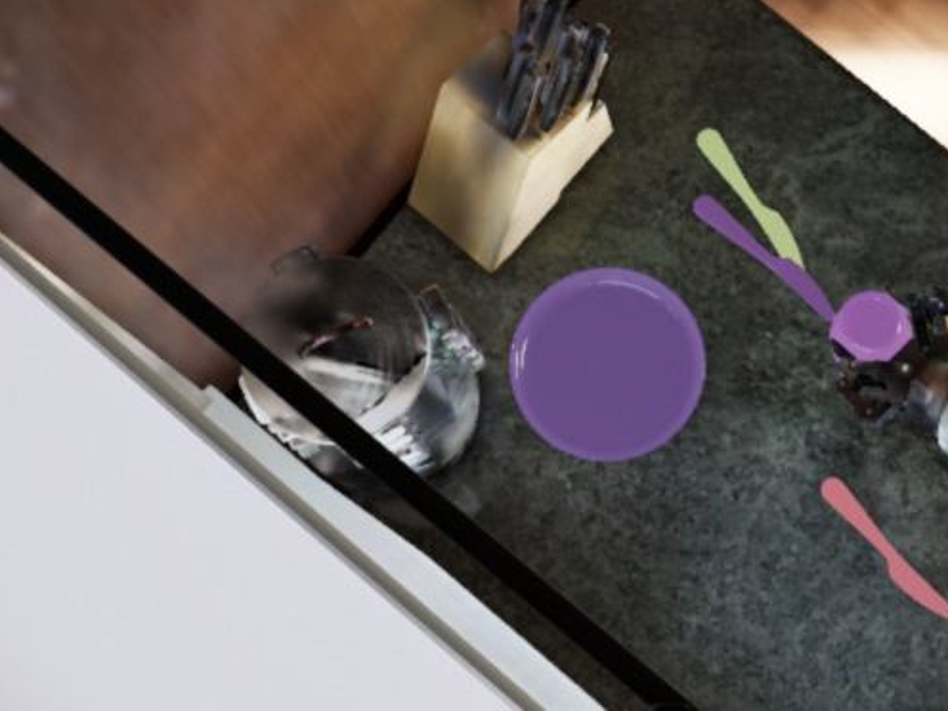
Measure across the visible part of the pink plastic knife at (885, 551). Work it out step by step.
Physical span ≈ 16.9 cm
Edges: (824, 481), (943, 617)
Apparent span = √((943 − 824)² + (617 − 481)²) = 181 px
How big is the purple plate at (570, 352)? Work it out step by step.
Physical span ≈ 18.5 cm
Edges: (510, 364), (705, 364)
Apparent span = 705 − 510 = 195 px
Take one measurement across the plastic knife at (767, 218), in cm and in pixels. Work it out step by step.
Physical span ≈ 16.4 cm
Edges: (703, 132), (804, 268)
Apparent span = √((804 − 703)² + (268 − 132)²) = 169 px
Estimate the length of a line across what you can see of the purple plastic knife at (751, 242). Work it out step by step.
Physical span ≈ 16.6 cm
Edges: (696, 198), (831, 307)
Apparent span = √((831 − 696)² + (307 − 198)²) = 174 px
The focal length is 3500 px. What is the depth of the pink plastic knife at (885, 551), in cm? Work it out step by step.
Distance = focal length × physical span / apparent span = 3500 × 16.9 / 181 = 326.8 cm
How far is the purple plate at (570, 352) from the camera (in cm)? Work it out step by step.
Distance = focal length × physical span / apparent span = 3500 × 18.5 / 195 = 332.1 cm
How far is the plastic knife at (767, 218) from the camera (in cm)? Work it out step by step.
Distance = focal length × physical span / apparent span = 3500 × 16.4 / 169 = 339.6 cm
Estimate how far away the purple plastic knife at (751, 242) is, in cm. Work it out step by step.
Distance = focal length × physical span / apparent span = 3500 × 16.6 / 174 = 333.9 cm
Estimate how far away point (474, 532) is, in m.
2.08
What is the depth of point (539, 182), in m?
3.24
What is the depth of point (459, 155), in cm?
322.5
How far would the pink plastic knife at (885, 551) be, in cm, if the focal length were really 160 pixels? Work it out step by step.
Distance = focal length × physical span / apparent span = 160 × 16.9 / 181 = 14.9 cm
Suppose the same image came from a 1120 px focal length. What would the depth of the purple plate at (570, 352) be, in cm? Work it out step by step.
Distance = focal length × physical span / apparent span = 1120 × 18.5 / 195 = 106.3 cm
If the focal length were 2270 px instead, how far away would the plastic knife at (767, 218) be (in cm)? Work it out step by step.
Distance = focal length × physical span / apparent span = 2270 × 16.4 / 169 = 220.3 cm
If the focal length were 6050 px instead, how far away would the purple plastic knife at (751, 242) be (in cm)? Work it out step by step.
Distance = focal length × physical span / apparent span = 6050 × 16.6 / 174 = 577.2 cm
